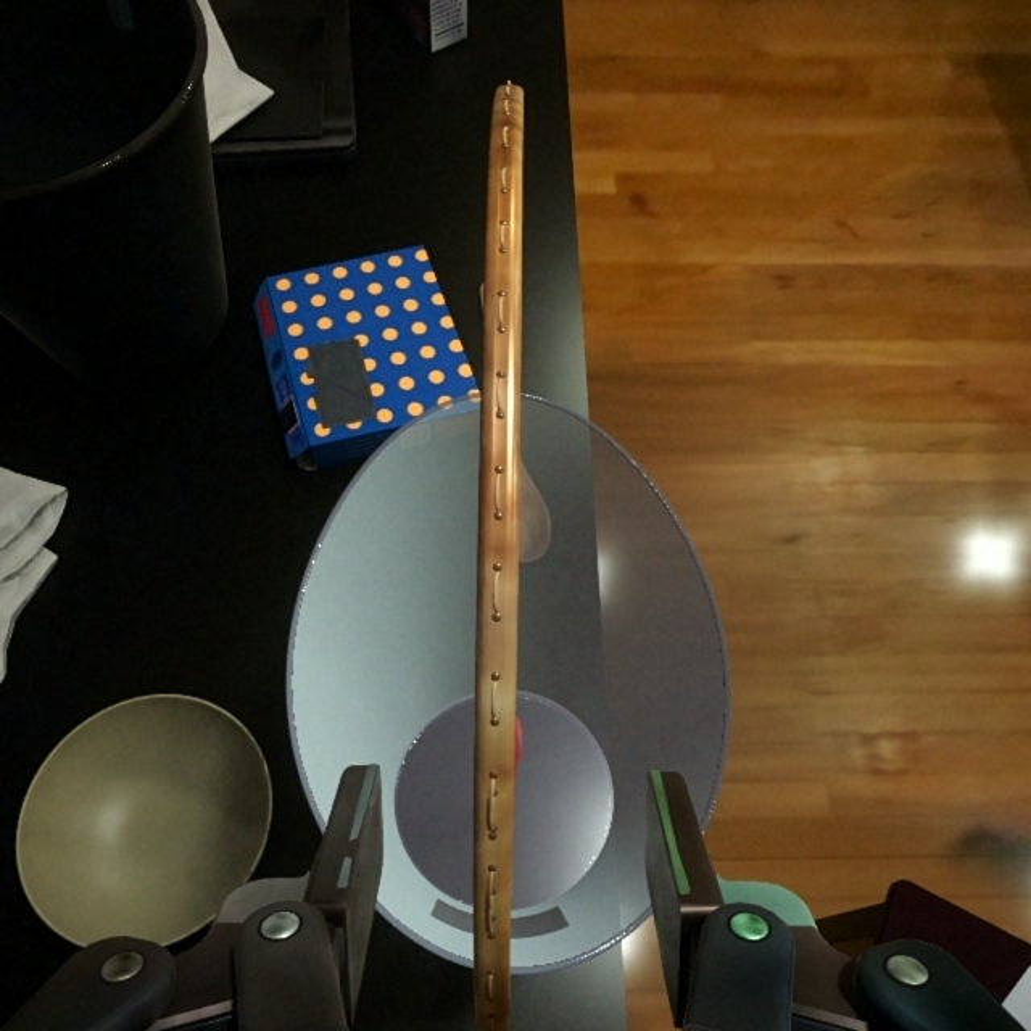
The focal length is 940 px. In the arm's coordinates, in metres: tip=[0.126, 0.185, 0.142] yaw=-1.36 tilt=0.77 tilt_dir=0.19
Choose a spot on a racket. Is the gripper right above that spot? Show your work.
Racket: at (490, 1009)
Where the gripper would land: (504, 913)
Error right in the image ≈ -0.005 m
Error up in the image ≈ -0.032 m
Image right, in the arm's axes = (cos(yaw), sin(yaw)) = (cos(-1.36), sin(-1.36)) = (0.209, -0.978)
Image up, in the arm's axes = (-sin(yaw), cos(yaw)) = (0.978, 0.209)
Move = error right × image right + error up × image up = -0.005 × (0.209, -0.978) + (-0.032) × (0.978, 0.209) = (-0.032, -0.002) m
New position = tip + move = (0.126, 0.185) + (-0.032, -0.002) = (0.094, 0.183) m
Distance to move = √((-0.032)² + (-0.002)²) = 0.032 m
Lined up (within 0.02 m)? 0.032 ≥ 0.02, so no
